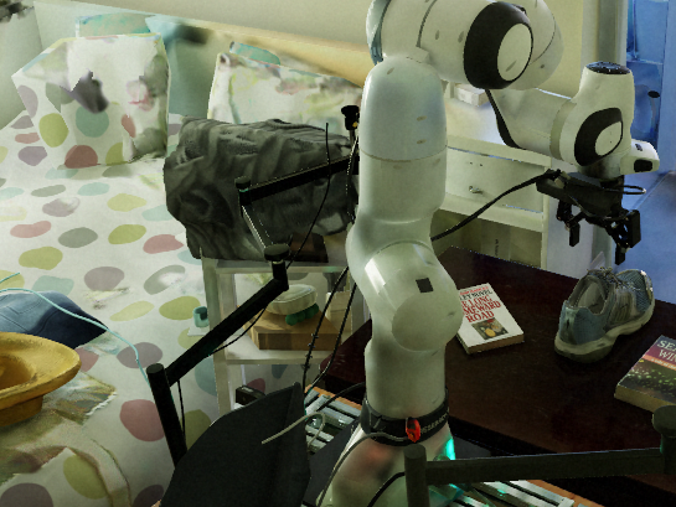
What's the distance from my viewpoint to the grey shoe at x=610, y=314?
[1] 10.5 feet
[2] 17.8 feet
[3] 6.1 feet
3
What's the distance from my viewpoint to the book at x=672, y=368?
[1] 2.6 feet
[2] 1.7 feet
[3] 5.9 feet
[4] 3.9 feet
3
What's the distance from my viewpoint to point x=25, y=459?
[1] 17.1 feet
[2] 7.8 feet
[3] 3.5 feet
2
